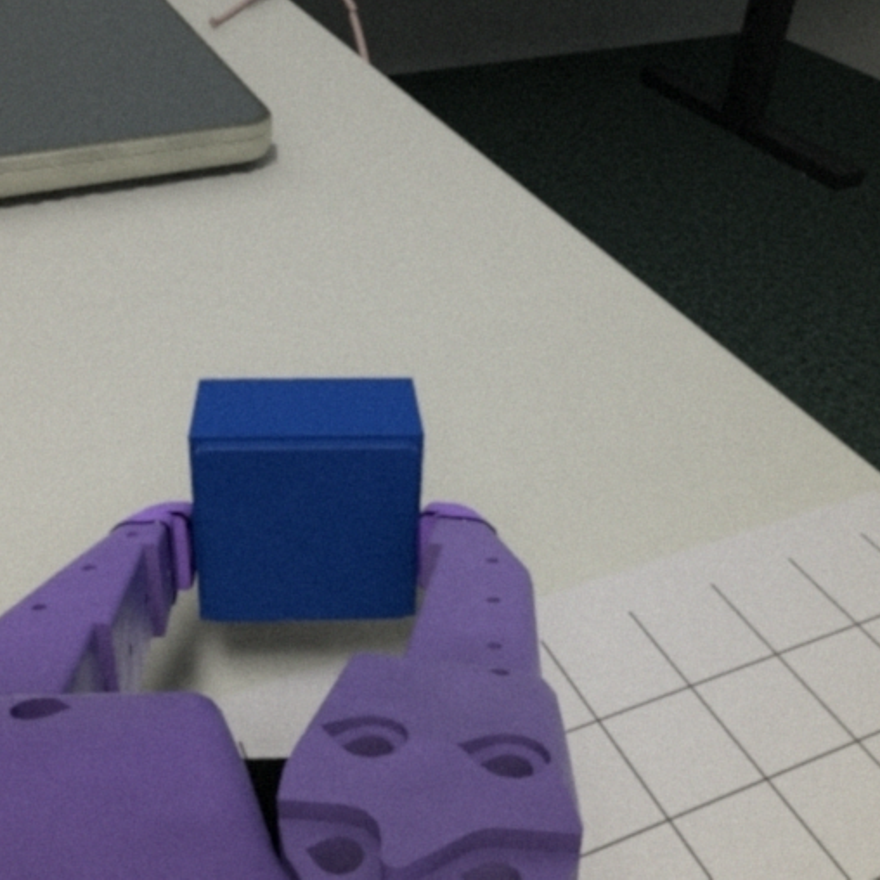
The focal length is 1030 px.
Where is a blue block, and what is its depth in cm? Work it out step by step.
Pixel: (307, 468)
Edge pixels: (305, 377), (305, 619)
Apparent span = 619 - 377 = 242 px
True span: about 3.5 cm
Depth = focal length * true span / apparent span = 1030 * 3.5 / 242 = 14.9 cm
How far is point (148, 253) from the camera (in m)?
0.271
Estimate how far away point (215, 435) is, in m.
0.137
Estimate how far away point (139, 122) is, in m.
0.301
